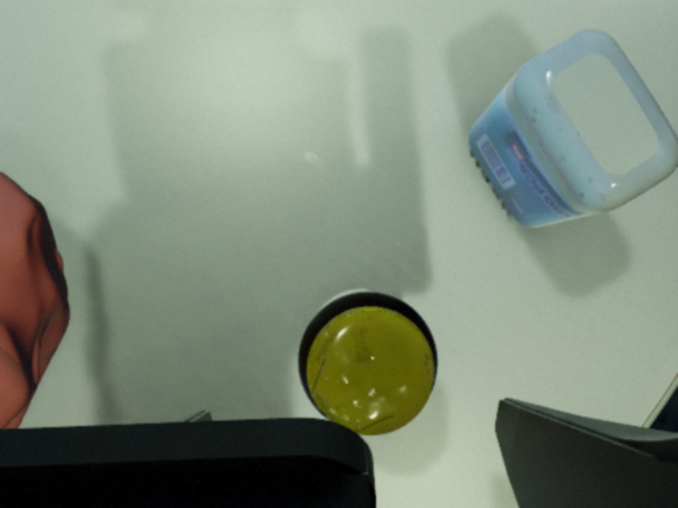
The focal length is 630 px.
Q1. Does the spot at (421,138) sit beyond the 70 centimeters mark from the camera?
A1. Nope.

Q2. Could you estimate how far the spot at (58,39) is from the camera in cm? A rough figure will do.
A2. 31 centimeters.

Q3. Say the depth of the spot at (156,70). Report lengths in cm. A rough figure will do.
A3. 31 centimeters.

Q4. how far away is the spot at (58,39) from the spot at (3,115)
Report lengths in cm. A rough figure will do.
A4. 5 centimeters.

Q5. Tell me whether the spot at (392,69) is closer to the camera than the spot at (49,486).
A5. Nope.

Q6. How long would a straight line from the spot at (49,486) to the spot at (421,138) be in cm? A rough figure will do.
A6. 28 centimeters.

